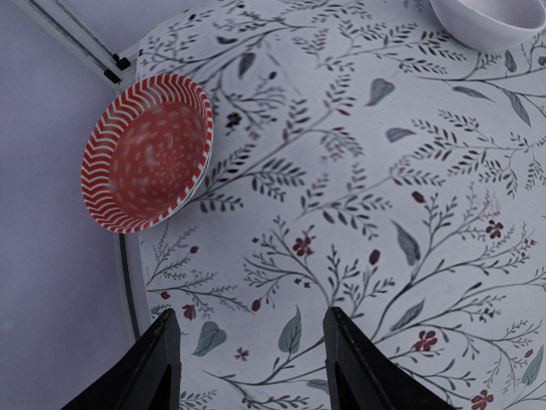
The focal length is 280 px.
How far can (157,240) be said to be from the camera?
0.21 meters

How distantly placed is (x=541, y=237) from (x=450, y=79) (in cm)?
14.6

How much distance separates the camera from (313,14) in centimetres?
22.7

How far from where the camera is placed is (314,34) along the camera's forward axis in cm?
22.0

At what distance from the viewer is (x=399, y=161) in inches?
7.05

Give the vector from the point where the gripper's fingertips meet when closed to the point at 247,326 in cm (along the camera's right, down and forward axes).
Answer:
(-1.0, 4.1, 8.3)

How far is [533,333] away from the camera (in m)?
0.12

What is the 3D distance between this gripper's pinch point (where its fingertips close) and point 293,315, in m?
0.09

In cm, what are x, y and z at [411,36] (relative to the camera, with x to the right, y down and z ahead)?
(12.6, -15.3, 19.8)

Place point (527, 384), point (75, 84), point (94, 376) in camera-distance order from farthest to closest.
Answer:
point (75, 84) → point (94, 376) → point (527, 384)

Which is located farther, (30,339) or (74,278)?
(74,278)

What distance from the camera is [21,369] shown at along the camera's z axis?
0.382 ft

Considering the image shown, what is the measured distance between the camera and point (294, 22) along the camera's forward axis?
0.23 m

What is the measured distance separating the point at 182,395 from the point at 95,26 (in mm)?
412

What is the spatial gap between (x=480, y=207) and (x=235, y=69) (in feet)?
0.76

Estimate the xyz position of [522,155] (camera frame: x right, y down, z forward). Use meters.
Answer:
(0.197, -0.039, 0.155)

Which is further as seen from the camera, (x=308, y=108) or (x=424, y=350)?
(x=308, y=108)

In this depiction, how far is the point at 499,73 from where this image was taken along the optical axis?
0.561ft

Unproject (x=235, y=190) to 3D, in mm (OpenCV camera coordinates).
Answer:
(-27, -11, 203)

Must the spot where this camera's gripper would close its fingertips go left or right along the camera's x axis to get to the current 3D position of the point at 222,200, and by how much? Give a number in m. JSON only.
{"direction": "left", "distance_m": 0.030}

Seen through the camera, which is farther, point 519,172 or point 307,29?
point 307,29

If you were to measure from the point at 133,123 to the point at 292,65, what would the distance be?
0.14 metres

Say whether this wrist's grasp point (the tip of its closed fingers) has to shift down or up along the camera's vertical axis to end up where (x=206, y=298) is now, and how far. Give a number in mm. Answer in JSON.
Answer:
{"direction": "down", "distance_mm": 25}

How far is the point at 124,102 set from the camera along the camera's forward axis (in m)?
0.19

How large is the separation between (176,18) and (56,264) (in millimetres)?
304

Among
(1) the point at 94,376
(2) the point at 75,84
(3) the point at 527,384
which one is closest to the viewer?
(3) the point at 527,384

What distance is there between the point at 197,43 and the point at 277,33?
88 mm
